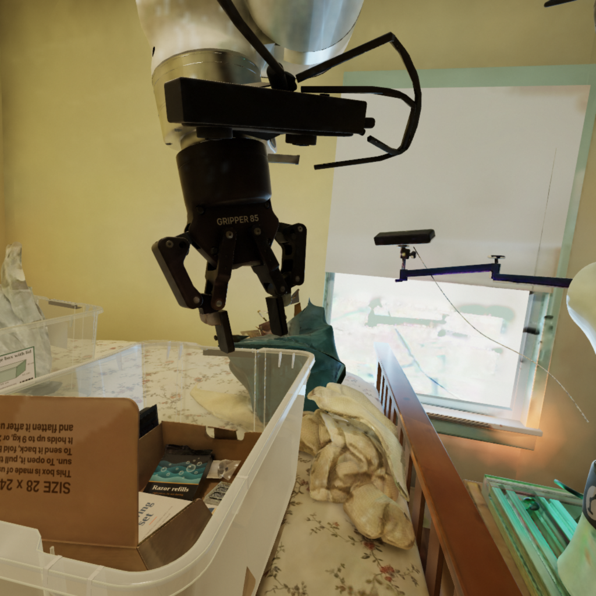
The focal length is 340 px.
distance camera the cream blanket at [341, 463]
About 667 millimetres.
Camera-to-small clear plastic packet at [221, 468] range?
Roughly 668 millimetres from the viewpoint.
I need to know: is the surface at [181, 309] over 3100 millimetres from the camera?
Nope
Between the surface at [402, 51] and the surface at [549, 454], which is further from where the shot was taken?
Probably the surface at [549, 454].
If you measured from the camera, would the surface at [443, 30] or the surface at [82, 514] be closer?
That's the surface at [82, 514].
